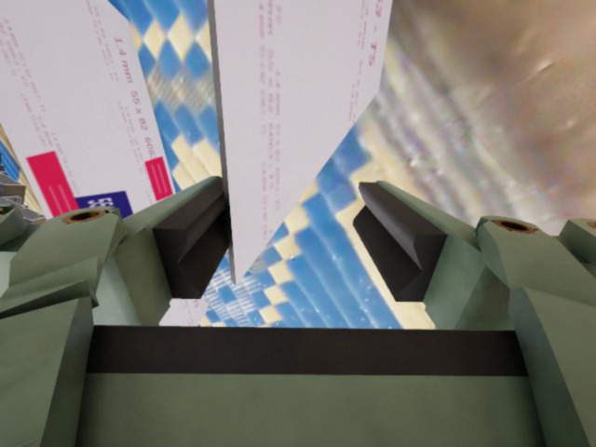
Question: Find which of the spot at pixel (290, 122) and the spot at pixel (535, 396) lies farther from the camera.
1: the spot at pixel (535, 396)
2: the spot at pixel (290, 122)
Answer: 2

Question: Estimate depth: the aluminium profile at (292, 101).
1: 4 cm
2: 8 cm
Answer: 2

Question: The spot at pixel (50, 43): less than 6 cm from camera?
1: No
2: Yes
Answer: 1

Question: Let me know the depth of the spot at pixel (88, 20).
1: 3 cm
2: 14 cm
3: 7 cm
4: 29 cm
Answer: 2

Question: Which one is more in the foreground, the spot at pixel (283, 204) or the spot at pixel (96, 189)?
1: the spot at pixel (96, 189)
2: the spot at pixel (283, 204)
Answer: 2

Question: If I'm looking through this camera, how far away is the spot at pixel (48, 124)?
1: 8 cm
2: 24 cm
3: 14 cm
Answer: 3

